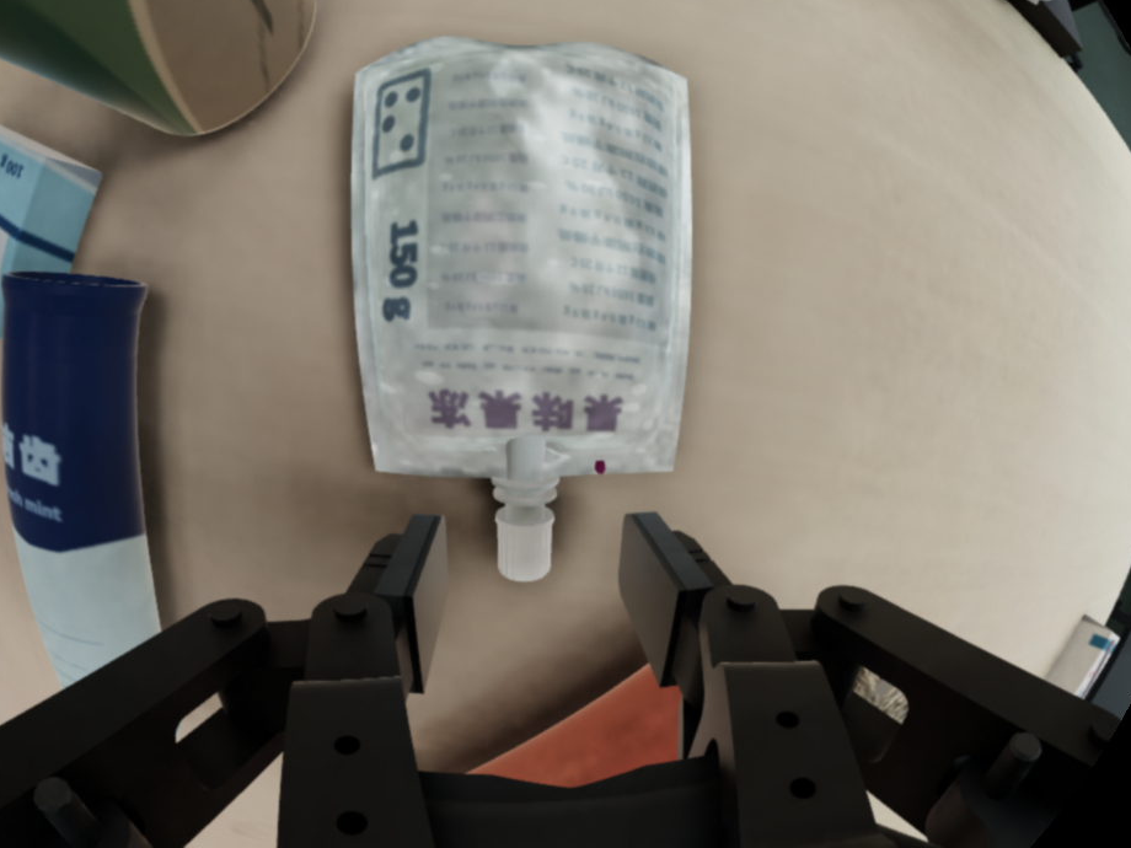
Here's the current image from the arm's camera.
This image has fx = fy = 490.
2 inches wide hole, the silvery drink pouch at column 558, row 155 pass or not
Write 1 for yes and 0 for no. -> 0
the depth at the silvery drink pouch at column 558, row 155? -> 91 millimetres
